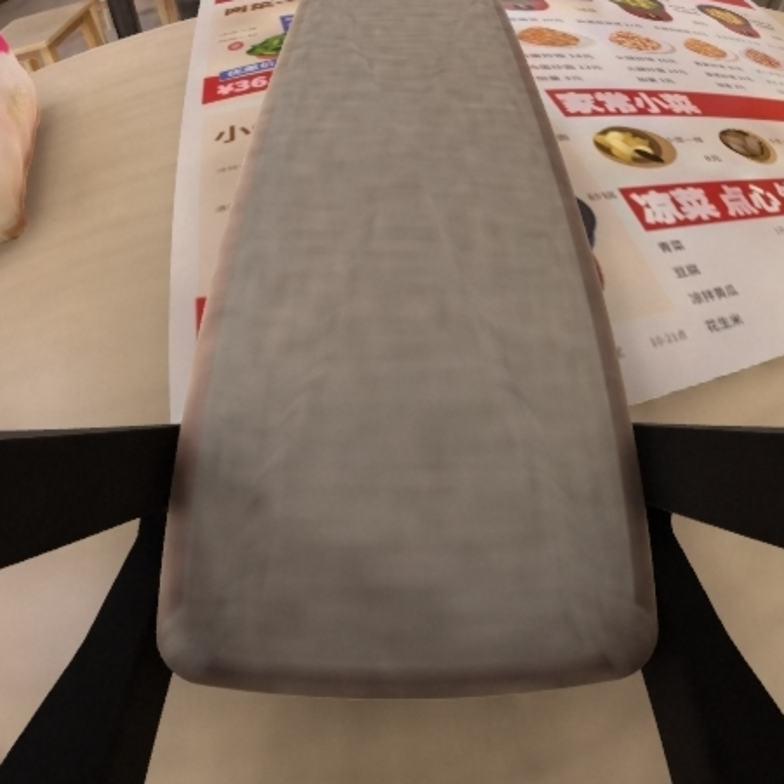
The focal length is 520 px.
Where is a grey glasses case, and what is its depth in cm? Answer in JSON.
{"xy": [404, 411], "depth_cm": 6.0}
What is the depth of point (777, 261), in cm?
14.2
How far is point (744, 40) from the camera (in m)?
0.243
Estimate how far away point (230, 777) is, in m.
0.075
